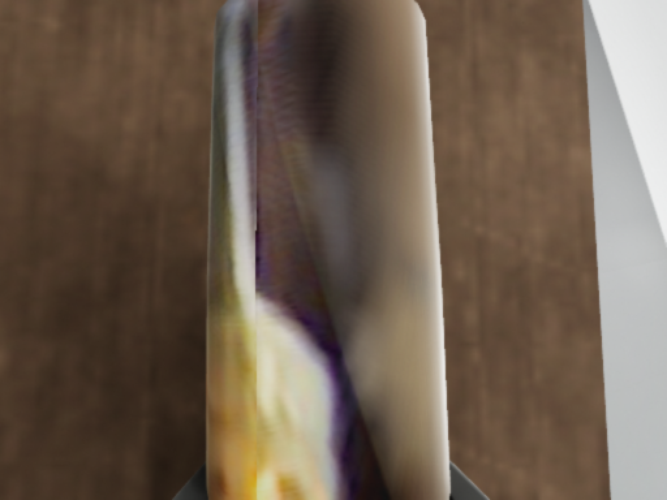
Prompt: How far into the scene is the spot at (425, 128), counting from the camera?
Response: about 93 mm

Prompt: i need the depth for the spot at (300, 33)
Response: about 85 mm

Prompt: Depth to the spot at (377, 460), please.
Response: about 79 mm

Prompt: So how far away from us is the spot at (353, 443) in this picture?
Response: about 78 mm

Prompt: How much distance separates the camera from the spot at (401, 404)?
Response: about 82 mm

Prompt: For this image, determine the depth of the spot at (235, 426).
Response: about 83 mm

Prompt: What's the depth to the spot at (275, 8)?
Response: about 87 mm

